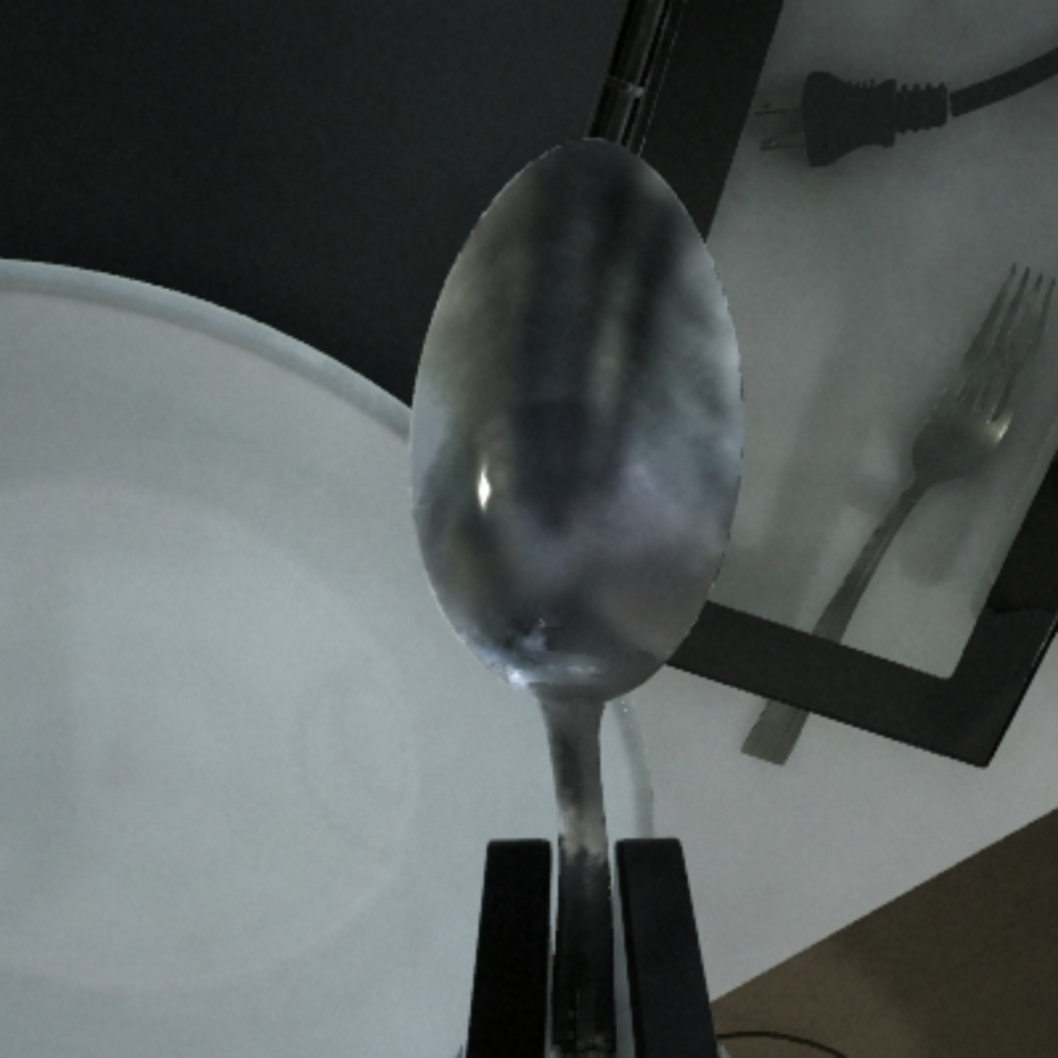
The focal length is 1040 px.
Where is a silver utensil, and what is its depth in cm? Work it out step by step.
Pixel: (591, 429)
Opposite edges: (433, 597), (706, 597)
Apparent span = 706 − 433 = 273 px
Physical span ≈ 2.8 cm
Distance = focal length × physical span / apparent span = 1040 × 2.8 / 273 = 10.7 cm
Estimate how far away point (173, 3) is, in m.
0.131
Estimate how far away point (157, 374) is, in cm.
13.4
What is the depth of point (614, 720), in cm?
14.9
